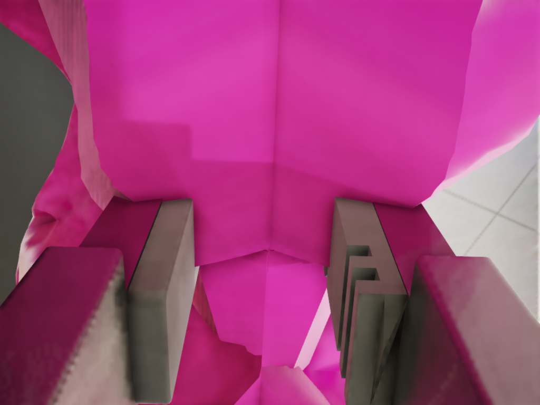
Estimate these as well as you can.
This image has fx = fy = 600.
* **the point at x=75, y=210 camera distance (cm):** 11.2
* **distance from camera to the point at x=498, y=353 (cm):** 3.5
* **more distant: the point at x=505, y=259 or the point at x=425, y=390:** point at x=505, y=259
